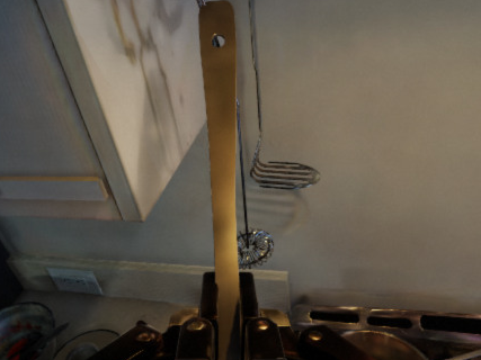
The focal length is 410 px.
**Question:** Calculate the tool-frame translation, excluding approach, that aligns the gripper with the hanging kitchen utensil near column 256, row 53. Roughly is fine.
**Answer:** Right: 4 cm, up: 11 cm

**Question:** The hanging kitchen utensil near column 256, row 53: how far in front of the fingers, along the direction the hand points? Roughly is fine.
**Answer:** About 30 cm

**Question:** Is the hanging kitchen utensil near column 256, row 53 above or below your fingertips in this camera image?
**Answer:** Above

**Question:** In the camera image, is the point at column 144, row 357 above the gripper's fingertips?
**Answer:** No

